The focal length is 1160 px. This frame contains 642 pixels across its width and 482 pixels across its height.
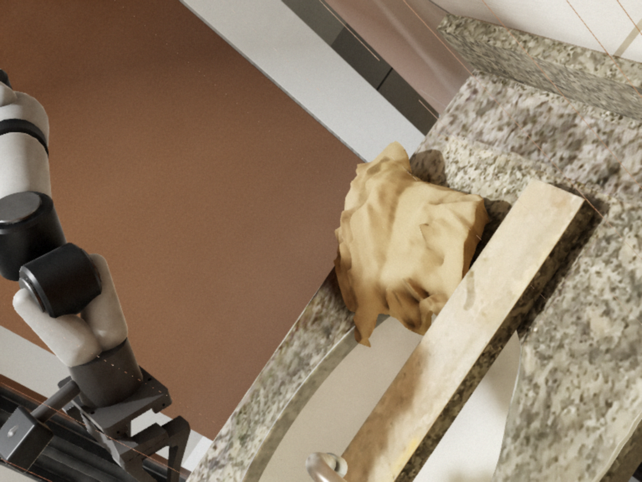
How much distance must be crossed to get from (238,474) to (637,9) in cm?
59.4

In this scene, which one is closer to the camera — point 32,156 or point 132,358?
point 132,358

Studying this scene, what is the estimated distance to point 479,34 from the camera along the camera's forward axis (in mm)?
1155

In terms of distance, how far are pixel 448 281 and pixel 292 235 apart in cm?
140.8

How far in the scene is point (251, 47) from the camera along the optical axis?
90.31 inches

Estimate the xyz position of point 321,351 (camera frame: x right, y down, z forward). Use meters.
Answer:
(0.000, 0.112, 1.184)

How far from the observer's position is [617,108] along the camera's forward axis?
3.506ft

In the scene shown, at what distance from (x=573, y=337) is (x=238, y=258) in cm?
150.3

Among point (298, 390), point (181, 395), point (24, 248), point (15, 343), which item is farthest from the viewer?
point (181, 395)

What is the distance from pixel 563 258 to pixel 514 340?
0.484 feet

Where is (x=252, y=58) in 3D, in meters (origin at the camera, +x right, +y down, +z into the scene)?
(-0.136, -0.362, 2.305)

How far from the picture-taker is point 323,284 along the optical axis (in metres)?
1.232

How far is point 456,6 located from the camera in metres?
1.191

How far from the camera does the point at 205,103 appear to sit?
227.9 cm

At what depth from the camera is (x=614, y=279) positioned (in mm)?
993

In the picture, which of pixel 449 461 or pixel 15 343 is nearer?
pixel 449 461

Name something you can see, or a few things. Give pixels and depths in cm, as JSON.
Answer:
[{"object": "tan rag", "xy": [388, 263], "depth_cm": 113.2}]

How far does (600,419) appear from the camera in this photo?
0.934 metres
